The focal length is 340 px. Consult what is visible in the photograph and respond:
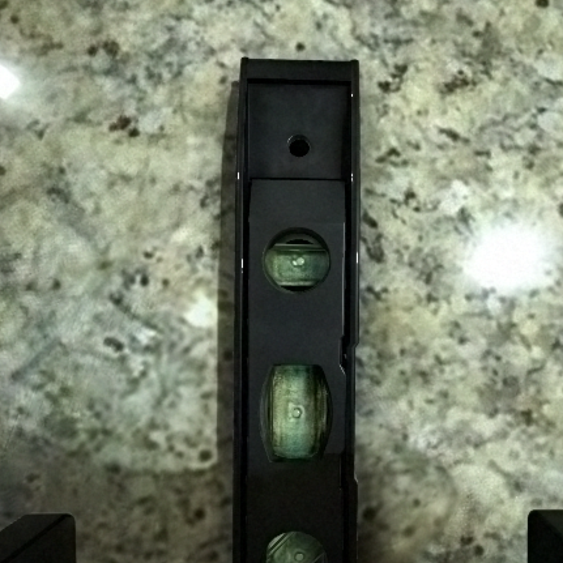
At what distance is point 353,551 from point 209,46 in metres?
0.175

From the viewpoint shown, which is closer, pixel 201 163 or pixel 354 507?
pixel 354 507

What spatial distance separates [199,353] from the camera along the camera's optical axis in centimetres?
12.2

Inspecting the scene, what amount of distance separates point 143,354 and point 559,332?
149 mm

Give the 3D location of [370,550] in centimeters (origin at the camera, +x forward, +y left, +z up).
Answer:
(10.7, -3.2, -9.6)

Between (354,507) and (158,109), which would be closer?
(354,507)

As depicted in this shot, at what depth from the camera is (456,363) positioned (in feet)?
0.365

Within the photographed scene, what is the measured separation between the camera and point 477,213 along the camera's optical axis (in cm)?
11.6

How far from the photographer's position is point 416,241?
0.385 feet

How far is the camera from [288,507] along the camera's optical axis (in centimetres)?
9.7

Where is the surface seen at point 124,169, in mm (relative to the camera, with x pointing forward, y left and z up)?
(131, 53, 38)

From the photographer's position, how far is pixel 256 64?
0.119 metres

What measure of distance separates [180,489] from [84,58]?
15.5cm

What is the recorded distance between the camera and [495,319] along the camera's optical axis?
4.38 inches

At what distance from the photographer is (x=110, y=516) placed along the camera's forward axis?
119 millimetres

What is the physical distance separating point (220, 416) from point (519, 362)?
0.109 meters

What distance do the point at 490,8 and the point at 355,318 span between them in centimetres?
12.3

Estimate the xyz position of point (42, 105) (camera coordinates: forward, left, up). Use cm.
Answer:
(13.7, 8.1, 6.0)

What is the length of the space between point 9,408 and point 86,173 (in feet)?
0.283

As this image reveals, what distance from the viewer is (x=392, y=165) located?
0.121 meters

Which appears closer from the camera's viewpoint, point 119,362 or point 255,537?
point 255,537
